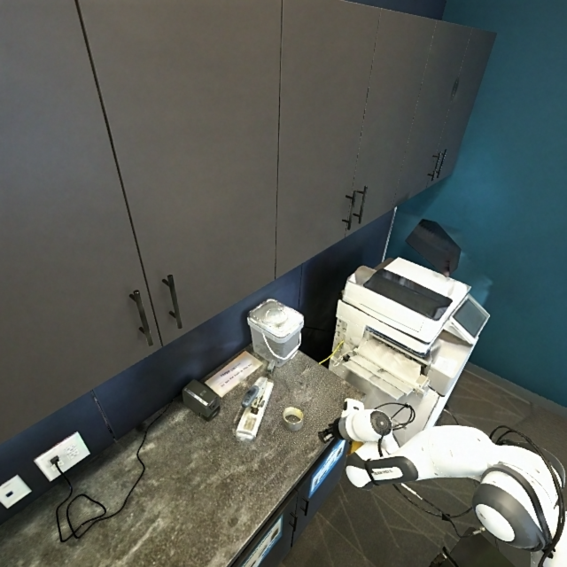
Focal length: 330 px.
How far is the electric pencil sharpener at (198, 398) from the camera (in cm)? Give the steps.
True size ≈ 18.0 cm
Edge pixels: (183, 388), (218, 411)
Size in the image = √((218 - 183)² + (411 - 388)²) = 42 px
Distance from the camera = focal length × true size / size in the image = 330 × 18.0 / 42 = 141.4 cm
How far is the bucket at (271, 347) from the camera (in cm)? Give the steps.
True size ≈ 24.2 cm
Edge pixels: (252, 341), (300, 343)
Size in the image = √((300 - 252)² + (343 - 341)²) = 48 px
Distance from the camera = focal length × true size / size in the image = 330 × 24.2 / 48 = 166.4 cm
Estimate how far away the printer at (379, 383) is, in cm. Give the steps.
True size ≈ 28.9 cm
Edge pixels: (344, 362), (400, 396)
Size in the image = √((400 - 344)² + (396 - 362)²) = 66 px
Distance from the camera = focal length × true size / size in the image = 330 × 28.9 / 66 = 144.5 cm
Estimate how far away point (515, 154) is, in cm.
196.0
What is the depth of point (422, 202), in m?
2.413
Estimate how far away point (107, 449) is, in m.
1.294
